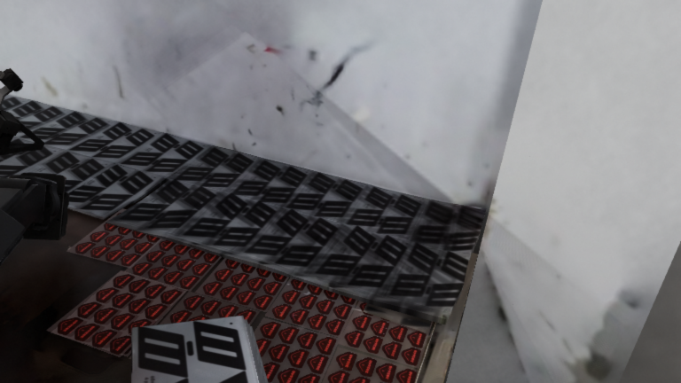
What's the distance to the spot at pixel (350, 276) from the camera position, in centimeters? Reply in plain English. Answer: The photo places the spot at pixel (350, 276) at a depth of 101.4 cm.
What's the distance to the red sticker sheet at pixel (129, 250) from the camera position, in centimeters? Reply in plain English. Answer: The photo places the red sticker sheet at pixel (129, 250) at a depth of 102.7 cm.
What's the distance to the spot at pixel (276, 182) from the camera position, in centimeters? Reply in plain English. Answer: The photo places the spot at pixel (276, 182) at a depth of 129.2 cm.
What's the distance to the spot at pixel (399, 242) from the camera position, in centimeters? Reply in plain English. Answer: The photo places the spot at pixel (399, 242) at a depth of 111.8 cm.
